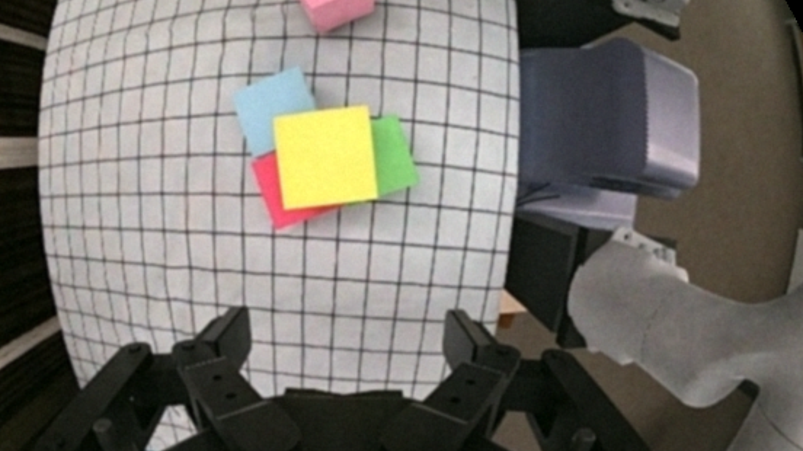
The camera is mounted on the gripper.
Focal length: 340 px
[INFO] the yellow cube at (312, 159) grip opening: 2.8 inches
